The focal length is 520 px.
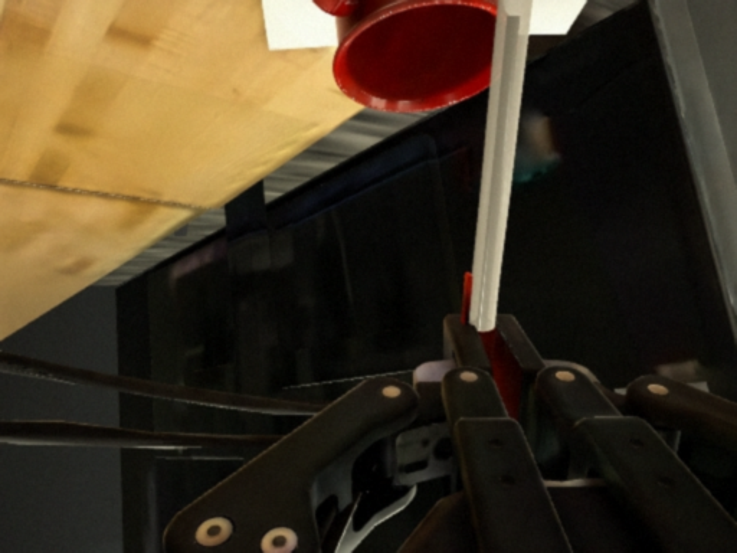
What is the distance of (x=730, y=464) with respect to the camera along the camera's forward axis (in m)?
0.11

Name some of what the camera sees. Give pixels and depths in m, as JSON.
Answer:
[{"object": "pen", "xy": [484, 311], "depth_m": 0.147}]

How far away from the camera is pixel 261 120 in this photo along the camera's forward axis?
448 mm

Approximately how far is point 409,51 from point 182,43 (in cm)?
15.5

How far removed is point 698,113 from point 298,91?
87.5cm

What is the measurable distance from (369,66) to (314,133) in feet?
0.69

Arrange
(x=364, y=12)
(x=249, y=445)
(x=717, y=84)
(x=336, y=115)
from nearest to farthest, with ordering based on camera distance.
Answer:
(x=249, y=445) < (x=364, y=12) < (x=336, y=115) < (x=717, y=84)

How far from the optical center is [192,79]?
1.247 feet

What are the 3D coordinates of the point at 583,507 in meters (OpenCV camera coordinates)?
(0.034, 0.037, 0.083)

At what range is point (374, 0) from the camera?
21.8 centimetres

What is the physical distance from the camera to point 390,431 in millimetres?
105

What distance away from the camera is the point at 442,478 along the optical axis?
119 mm

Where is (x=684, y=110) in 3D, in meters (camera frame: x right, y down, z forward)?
(0.595, -0.313, 0.977)

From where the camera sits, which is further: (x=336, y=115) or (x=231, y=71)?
(x=336, y=115)

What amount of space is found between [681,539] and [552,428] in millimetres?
48

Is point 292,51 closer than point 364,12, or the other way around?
point 364,12

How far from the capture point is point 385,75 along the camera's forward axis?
0.29m

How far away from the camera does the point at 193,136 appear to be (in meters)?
0.46
